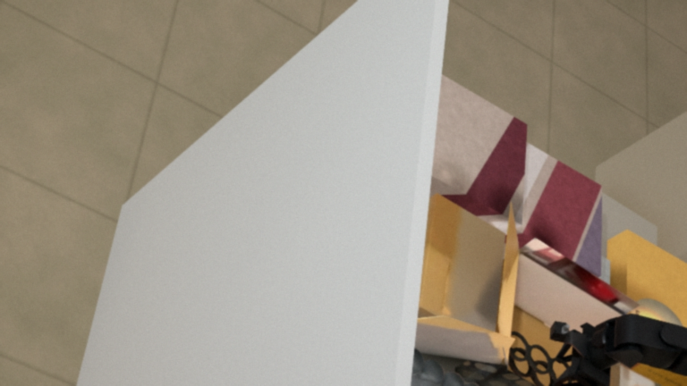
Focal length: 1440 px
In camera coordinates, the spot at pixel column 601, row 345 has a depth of 243 cm.
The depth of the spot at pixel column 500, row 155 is 258 cm.
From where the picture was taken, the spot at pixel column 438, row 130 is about 251 cm away.
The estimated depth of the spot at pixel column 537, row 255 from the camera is 251 cm.
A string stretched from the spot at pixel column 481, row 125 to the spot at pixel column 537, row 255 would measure 26 cm.
